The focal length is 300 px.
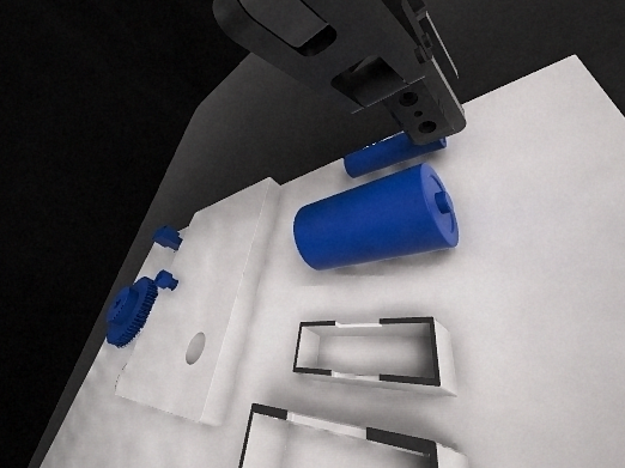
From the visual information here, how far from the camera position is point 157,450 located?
172 mm

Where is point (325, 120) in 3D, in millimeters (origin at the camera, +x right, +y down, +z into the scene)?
(8, -101, 253)

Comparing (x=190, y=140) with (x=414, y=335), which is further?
(x=190, y=140)

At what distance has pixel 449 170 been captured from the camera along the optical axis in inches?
5.68

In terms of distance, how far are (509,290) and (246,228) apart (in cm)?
14.5

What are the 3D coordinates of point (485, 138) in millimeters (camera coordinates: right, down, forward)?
(74, -45, 141)

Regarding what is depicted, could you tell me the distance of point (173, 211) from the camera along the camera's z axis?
0.392 meters

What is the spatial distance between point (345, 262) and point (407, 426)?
0.184 feet

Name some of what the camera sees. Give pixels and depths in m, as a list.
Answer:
- thin blue rod [398,153]: 0.155 m
- large blue cylinder [338,235]: 0.126 m
- large blue gear [123,315]: 0.258 m

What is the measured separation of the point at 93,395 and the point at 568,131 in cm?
35.0

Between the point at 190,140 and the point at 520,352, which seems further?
the point at 190,140

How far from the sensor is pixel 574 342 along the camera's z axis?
0.096m

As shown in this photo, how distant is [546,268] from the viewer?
107 millimetres

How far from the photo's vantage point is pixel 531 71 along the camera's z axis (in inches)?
5.96

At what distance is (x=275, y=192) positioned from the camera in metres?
0.220

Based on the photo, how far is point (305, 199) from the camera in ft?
0.661

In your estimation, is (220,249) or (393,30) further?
(220,249)
